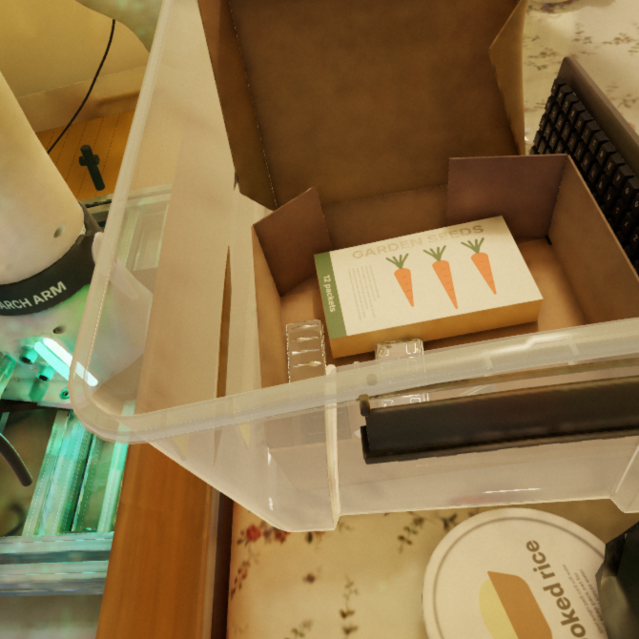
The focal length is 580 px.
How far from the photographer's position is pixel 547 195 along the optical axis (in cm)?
56.7

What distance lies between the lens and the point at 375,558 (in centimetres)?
44.2

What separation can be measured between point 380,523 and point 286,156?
0.388m

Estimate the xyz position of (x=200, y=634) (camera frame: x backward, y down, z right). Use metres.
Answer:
(-0.323, 0.185, -0.070)

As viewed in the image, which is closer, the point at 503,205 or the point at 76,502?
the point at 76,502

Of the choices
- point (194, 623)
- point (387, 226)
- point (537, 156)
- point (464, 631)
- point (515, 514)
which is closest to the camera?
point (194, 623)

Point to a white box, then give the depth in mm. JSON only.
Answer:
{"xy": [488, 296], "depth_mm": 531}

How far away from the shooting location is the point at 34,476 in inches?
21.77

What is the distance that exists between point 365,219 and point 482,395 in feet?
1.429

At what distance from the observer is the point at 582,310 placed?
54.2cm

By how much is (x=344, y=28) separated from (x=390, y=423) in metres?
0.487

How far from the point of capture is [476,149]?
64.3 cm

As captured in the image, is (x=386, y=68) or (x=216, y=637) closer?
(x=216, y=637)

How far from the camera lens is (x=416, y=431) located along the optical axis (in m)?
0.232

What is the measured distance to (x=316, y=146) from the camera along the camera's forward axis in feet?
2.064

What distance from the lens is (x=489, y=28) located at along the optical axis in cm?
60.3

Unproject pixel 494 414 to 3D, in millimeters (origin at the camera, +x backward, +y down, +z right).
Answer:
(-229, 37, 67)

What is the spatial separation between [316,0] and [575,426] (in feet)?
1.665
